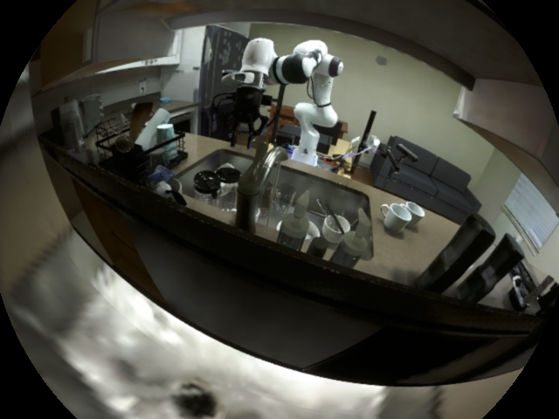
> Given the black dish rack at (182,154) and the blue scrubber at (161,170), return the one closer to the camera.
the blue scrubber
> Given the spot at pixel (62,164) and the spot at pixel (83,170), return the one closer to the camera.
the spot at pixel (83,170)
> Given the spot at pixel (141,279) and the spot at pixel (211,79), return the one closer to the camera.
the spot at pixel (141,279)
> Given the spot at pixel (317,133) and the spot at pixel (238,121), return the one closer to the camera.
the spot at pixel (238,121)
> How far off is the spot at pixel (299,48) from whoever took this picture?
23.2 inches
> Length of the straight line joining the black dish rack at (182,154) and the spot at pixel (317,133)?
29.5 inches
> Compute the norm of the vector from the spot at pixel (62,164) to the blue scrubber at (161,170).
29.8 inches
